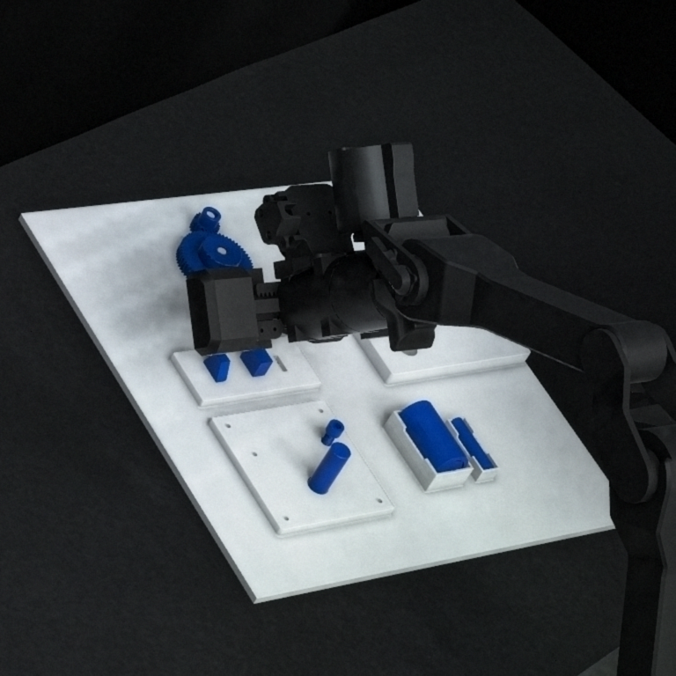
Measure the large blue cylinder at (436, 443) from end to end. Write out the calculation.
Physical span ≈ 6.2 cm
Endpoints: (410, 404), (454, 470)
Span in pixels = √((454 − 410)² + (470 − 404)²) = 79 px
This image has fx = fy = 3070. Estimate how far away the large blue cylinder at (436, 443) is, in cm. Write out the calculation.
Distance = focal length × physical span ÷ span in pixels = 3070 × 6.2 ÷ 79 = 240.9 cm
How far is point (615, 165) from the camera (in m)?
2.771
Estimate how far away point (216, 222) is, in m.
2.442
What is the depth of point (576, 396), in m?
2.517
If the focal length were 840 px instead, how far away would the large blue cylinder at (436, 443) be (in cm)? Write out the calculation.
Distance = focal length × physical span ÷ span in pixels = 840 × 6.2 ÷ 79 = 65.9 cm
